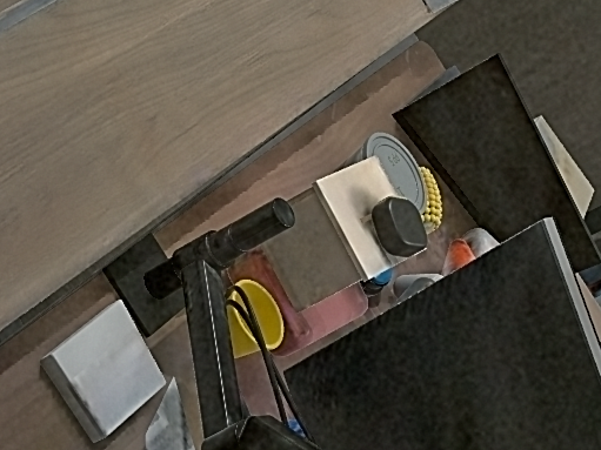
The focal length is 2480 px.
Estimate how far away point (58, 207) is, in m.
2.54
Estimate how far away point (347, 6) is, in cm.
320.8
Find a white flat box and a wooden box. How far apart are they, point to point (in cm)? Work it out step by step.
White flat box: at (89, 364), depth ≈ 257.5 cm
Wooden box: at (312, 249), depth ≈ 282.0 cm
Gap across the image ≈ 25.3 cm
Depth gap = 282.0 − 257.5 = 24.5 cm
Total distance = √(gap across the image² + depth gap²) = √(25.3² + 24.5²) = 35.2 cm
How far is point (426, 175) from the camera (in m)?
3.25
